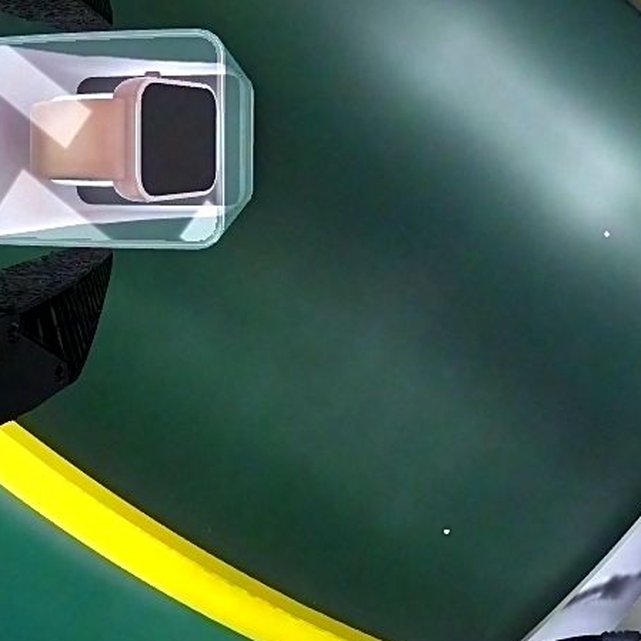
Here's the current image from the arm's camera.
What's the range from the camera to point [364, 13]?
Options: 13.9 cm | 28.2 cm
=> 28.2 cm
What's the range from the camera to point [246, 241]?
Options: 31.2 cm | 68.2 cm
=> 31.2 cm
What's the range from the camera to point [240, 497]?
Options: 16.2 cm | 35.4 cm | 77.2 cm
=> 35.4 cm
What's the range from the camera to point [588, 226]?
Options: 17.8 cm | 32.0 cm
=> 32.0 cm
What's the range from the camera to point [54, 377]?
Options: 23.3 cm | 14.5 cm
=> 14.5 cm
